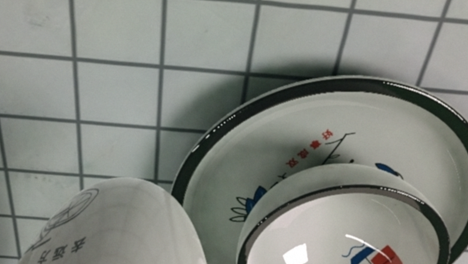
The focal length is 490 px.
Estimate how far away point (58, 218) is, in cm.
17.0
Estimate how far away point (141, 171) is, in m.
0.305
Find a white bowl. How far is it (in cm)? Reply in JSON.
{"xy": [326, 262], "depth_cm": 31.1}
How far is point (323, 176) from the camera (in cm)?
24.2
